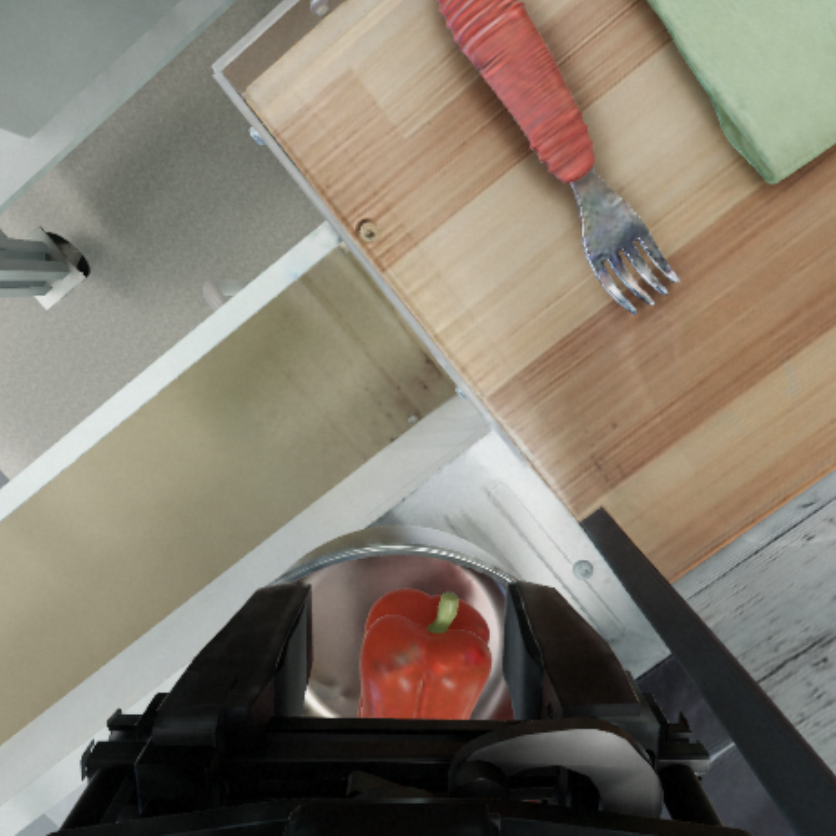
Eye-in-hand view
[request] Relative to my fingertips, how far to the side is the red bell pepper seen at (447, 668)? A rough figure will do.
[reply] Right: 1 cm
[request] How far in front of the tool tip does the fork seen at (546, 111) sit along the tool axis, ignoring sideways offset? A rough figure will do.
[reply] 8 cm
[request] Q: in the gripper's own frame, how should the end effector translate to align with the fork seen at (546, 111)? A rough figure will do.
[reply] Right: 4 cm and up: 13 cm
[request] If you want to line up with the point at (748, 570), is it a left or a right move?
[reply] Right
[request] I want to know the distance between the gripper fingertips and the point at (755, 184). A rough figure will do.
[reply] 19 cm
[request] In the direction the gripper is pointing, how far off is the point at (748, 570)? A rough figure will do.
[reply] 8 cm
[request] In the picture from the camera on the wrist, what's the up/down difference between the red bell pepper seen at (447, 668) and the gripper's direction line? A rough figure will do.
[reply] Down: 3 cm
